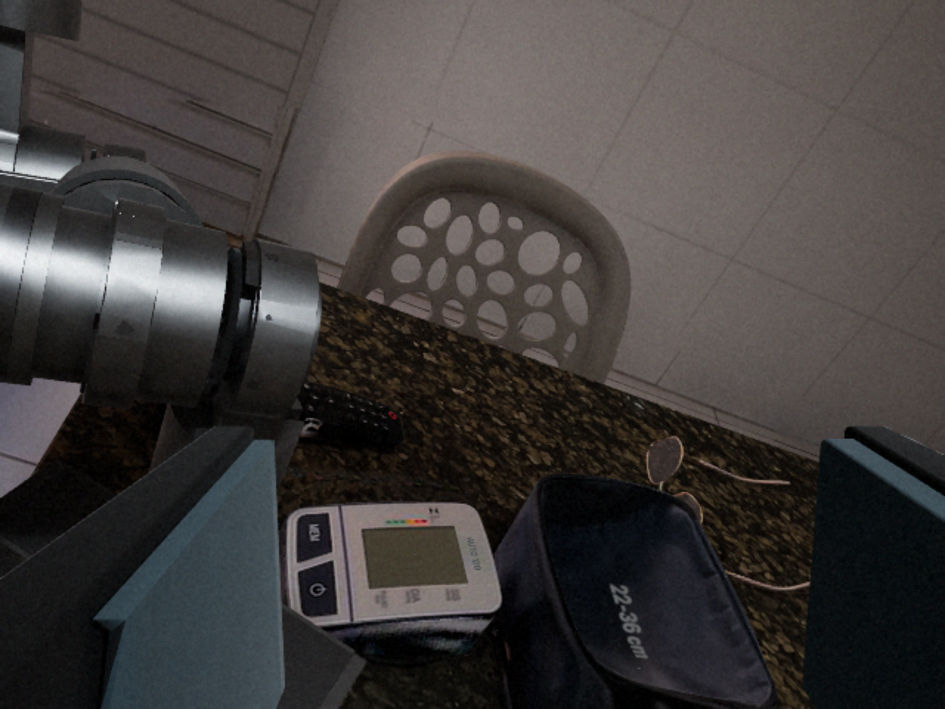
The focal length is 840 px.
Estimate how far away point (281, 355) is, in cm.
22.7
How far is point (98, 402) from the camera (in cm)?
22.2
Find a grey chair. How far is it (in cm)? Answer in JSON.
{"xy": [402, 207], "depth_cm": 100.8}
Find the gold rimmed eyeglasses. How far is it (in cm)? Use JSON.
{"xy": [669, 461], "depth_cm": 78.1}
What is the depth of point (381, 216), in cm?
99.9
